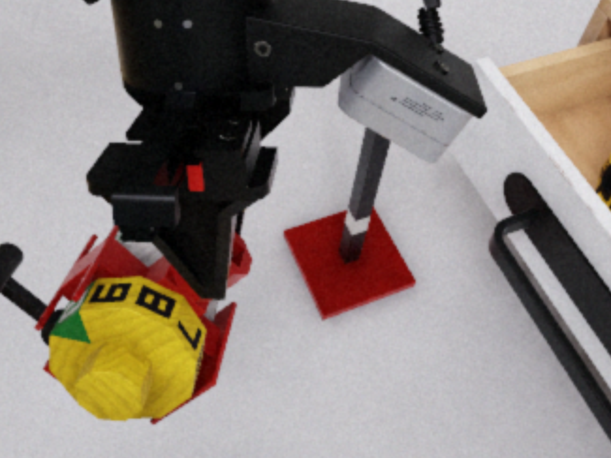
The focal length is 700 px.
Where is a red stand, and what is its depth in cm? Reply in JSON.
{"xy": [337, 274], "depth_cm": 52.0}
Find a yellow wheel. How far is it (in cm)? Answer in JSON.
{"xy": [123, 348], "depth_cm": 27.9}
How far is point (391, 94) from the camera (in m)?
0.236
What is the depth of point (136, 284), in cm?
28.6
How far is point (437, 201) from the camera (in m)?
0.580
